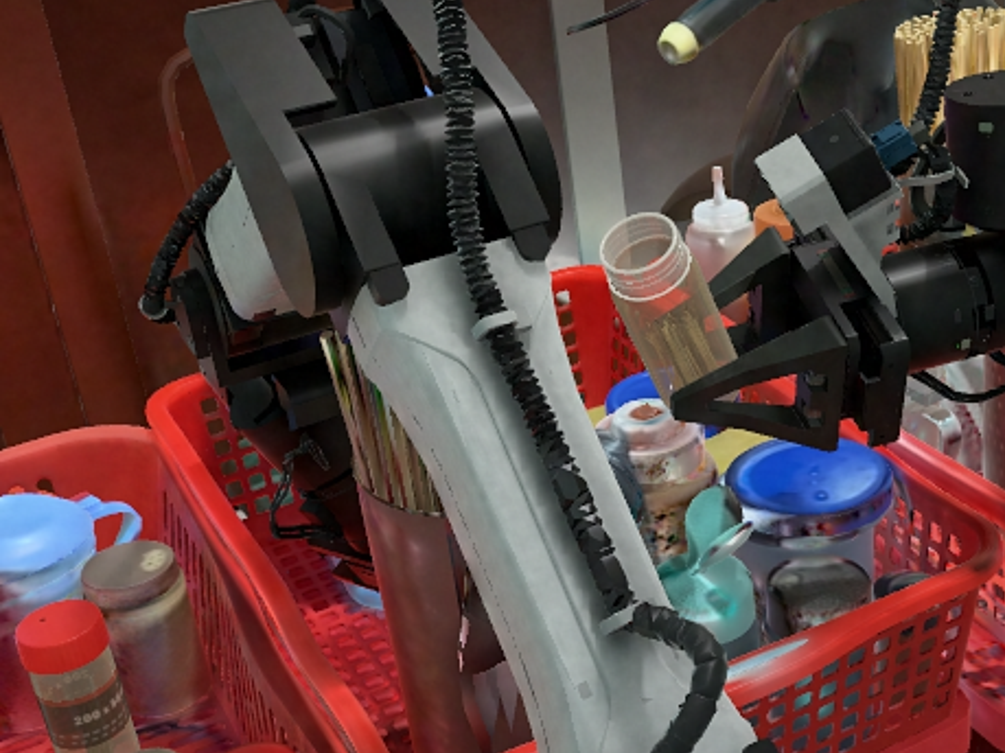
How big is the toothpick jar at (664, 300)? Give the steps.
Real size ≈ 7.8 cm
Edges: (623, 219), (702, 376)
Size in pixels = √((702 − 623)² + (376 − 219)²) = 176 px
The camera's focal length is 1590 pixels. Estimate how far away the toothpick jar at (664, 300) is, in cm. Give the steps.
Depth = focal length × real size ÷ size in pixels = 1590 × 7.8 ÷ 176 = 70.5 cm
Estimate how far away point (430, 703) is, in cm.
75.0
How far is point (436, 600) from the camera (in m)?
0.71
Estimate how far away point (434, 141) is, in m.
0.53
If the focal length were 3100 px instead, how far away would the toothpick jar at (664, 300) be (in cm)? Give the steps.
Depth = focal length × real size ÷ size in pixels = 3100 × 7.8 ÷ 176 = 137.4 cm
